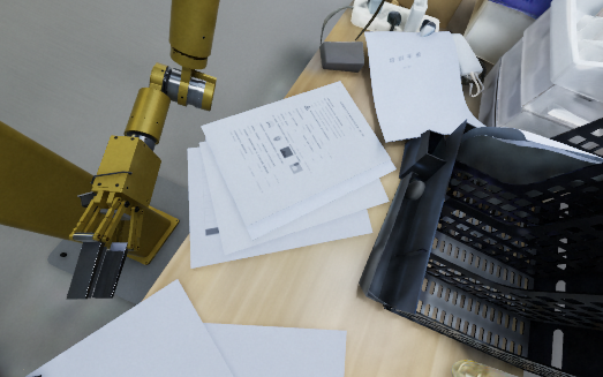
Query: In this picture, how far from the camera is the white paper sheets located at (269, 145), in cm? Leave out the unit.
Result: 52.0
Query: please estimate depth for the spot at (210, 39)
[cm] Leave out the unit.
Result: 50.2
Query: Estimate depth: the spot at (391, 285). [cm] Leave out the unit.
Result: 41.6
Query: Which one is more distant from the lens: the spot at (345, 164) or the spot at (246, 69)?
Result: spot at (246, 69)
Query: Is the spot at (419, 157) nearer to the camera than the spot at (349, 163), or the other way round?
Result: spot at (419, 157)
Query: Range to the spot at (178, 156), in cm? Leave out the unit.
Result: 133.0
